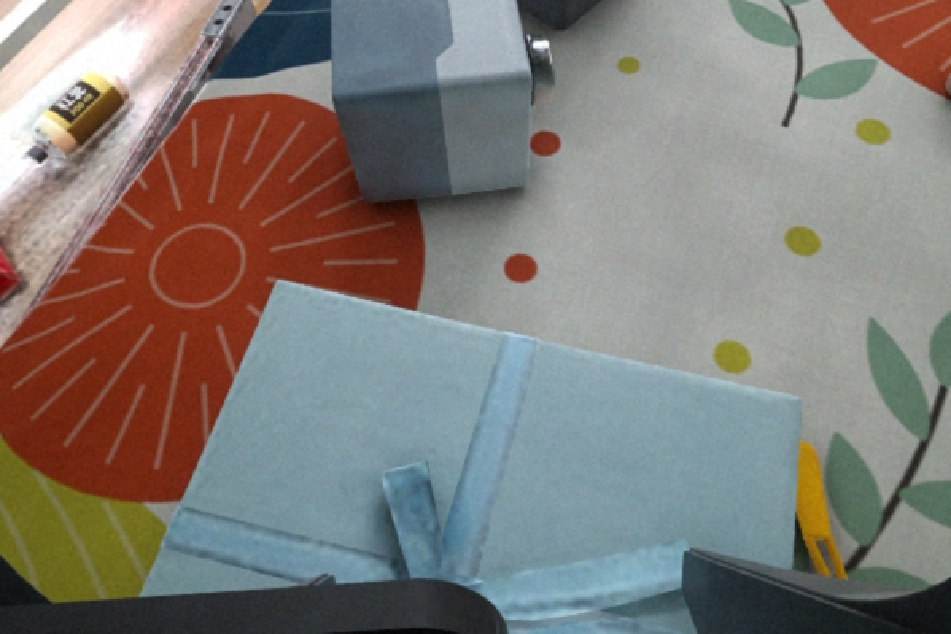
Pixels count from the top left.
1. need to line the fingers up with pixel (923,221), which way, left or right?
Right
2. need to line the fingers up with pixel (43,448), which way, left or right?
Left
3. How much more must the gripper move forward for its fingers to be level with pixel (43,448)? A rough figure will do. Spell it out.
Eleven centimetres
